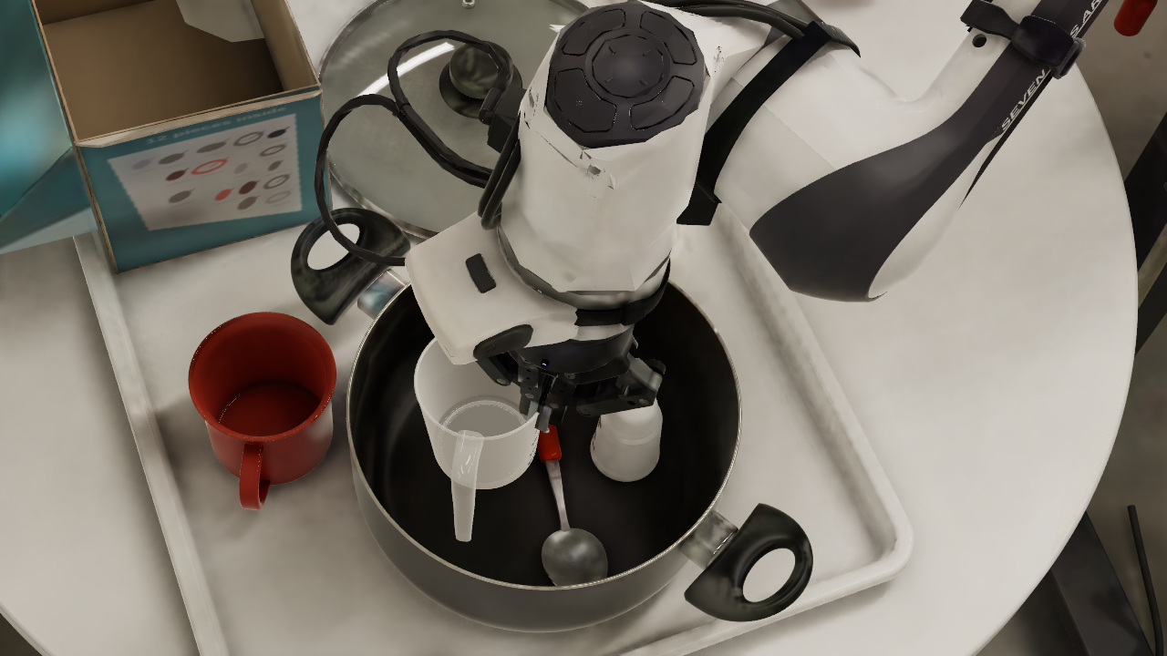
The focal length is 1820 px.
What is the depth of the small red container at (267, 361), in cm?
118.5
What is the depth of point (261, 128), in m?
1.173
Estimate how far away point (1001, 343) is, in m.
1.289
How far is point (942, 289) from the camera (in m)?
1.307
